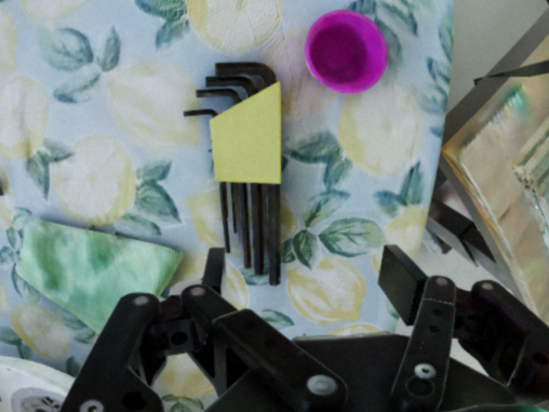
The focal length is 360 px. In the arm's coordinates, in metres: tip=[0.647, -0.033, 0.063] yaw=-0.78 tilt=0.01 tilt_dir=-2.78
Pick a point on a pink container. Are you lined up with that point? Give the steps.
Pink container: at (345, 55)
Where the gripper would land: (279, 192)
Error right in the picture ≈ 0.049 m
Error up in the picture ≈ 0.110 m
Picture right, in the arm's axes = (cos(yaw), sin(yaw)) = (cos(-0.78), sin(-0.78)) = (0.711, -0.703)
Picture up, in the arm's axes = (-sin(yaw), cos(yaw)) = (0.703, 0.711)
Move = error right × picture right + error up × picture up = 0.049 × (0.711, -0.703) + 0.110 × (0.703, 0.711) = (0.112, 0.044) m
New position = tip + move = (0.647, -0.033) + (0.112, 0.044) = (0.759, 0.011) m
Distance to move = √(0.112² + 0.044²) = 0.120 m
Lined up (within 0.02 m)? 0.120 ≥ 0.02, so no
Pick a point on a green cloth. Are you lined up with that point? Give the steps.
Green cloth: at (67, 256)
Where the gripper would land: (279, 192)
Error right in the picture ≈ -0.186 m
Error up in the picture ≈ -0.055 m
Picture right, in the arm's axes = (cos(yaw), sin(yaw)) = (cos(-0.78), sin(-0.78)) = (0.711, -0.703)
Picture up, in the arm's axes = (-sin(yaw), cos(yaw)) = (0.703, 0.711)
Move = error right × picture right + error up × picture up = -0.186 × (0.711, -0.703) + (-0.055) × (0.703, 0.711) = (-0.171, 0.092) m
New position = tip + move = (0.647, -0.033) + (-0.171, 0.092) = (0.476, 0.059) m
Distance to move = √((-0.171)² + 0.092²) = 0.194 m
Lined up (within 0.02 m)? 0.194 ≥ 0.02, so no
